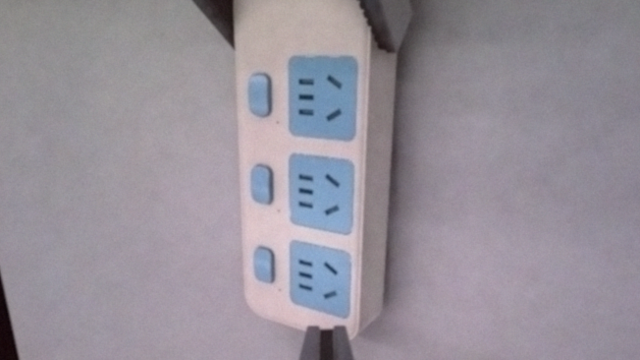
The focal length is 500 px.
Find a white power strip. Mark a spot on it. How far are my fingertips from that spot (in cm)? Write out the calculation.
Where the fingertips would meet: pixel (326, 357), depth ~ 17.5 cm
White power strip: pixel (315, 217), depth ~ 23.1 cm
Ahead = object depth - fingertip depth = 23.1 - 17.5 = 5.6 cm
Right of the fingertips ~ -0.5 cm
Down from the fingertips ~ -5.0 cm
Straight-line distance = sqrt(ahead**2 + right**2 + down**2) = sqrt(5.6**2 + (-0.5)**2 + (-5.0)**2) = 7.5 cm
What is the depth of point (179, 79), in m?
0.306
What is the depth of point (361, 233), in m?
0.222
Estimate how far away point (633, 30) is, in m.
0.180
